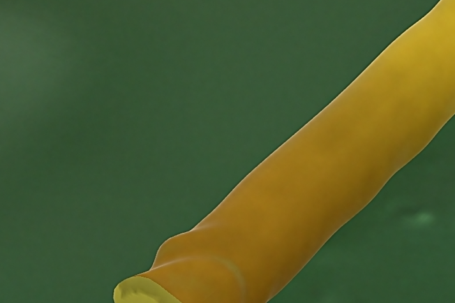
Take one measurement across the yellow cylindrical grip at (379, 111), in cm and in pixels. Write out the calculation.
Real span ≈ 3.5 cm
Edge pixels: (352, 81), (417, 154)
Span in the image = sqrt((417 - 352)^2 + (154 - 81)^2) = 98 px
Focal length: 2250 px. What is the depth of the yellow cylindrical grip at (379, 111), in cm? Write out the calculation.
Depth = focal length * real span / span in the image = 2250 * 3.5 / 98 = 80.4 cm
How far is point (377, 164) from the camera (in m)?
0.78
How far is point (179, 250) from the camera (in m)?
0.72
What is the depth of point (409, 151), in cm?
79.5
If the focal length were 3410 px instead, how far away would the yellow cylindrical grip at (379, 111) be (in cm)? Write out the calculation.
Depth = focal length * real span / span in the image = 3410 * 3.5 / 98 = 121.8 cm
